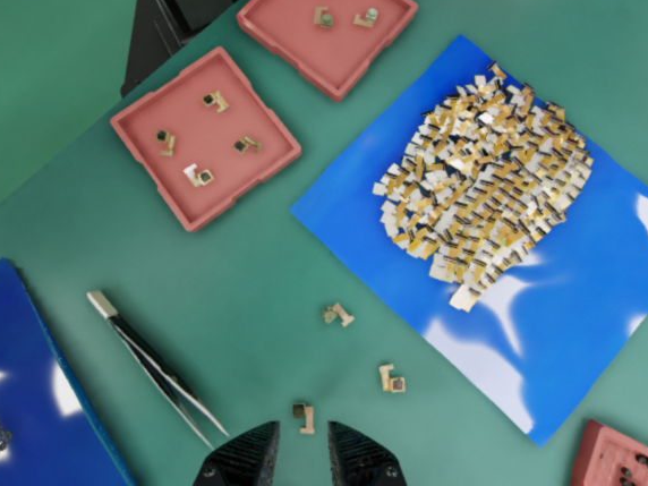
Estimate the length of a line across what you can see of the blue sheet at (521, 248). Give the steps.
Real span ≈ 22.9 cm
Edges: (379, 116), (624, 344)
Apparent span = √((624 − 379)² + (344 − 116)²) = 335 px
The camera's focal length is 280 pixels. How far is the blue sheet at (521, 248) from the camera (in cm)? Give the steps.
Depth = focal length × real span / apparent span = 280 × 22.9 / 335 = 19.1 cm
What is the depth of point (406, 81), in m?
0.218
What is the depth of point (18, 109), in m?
0.999
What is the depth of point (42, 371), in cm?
18.1
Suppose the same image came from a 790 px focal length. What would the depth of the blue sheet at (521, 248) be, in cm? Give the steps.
Depth = focal length × real span / apparent span = 790 × 22.9 / 335 = 54.0 cm
